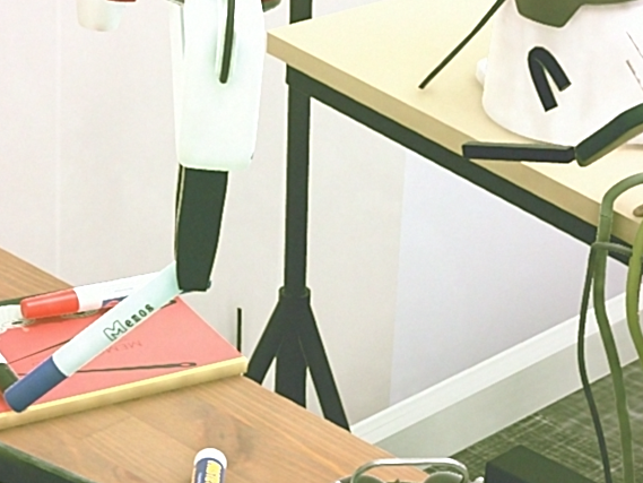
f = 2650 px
<question>What distance is the blue ended marker located at <94, 344> from the camera at, in feet? Roughly is fine.</question>
<answer>about 5 feet</answer>
<question>Looking at this photo, is the point at <121, 446> or the point at <225, 113> farther from where the picture was taken?</question>
<answer>the point at <121, 446></answer>
<question>Depth-wise, the point at <353, 68> or the point at <101, 457>: which comes first?</question>
<answer>the point at <101, 457></answer>
<question>Find the depth of the point at <8, 397>. Give it in feet. Roughly is fine.</question>
<answer>about 5 feet</answer>
<question>From the camera, how far is the point at <450, 94>, in feet? Roughly is fine.</question>
<answer>about 7 feet</answer>
<question>The point at <147, 309> is how far from the camera, in feet? Roughly is fine.</question>
<answer>about 5 feet</answer>
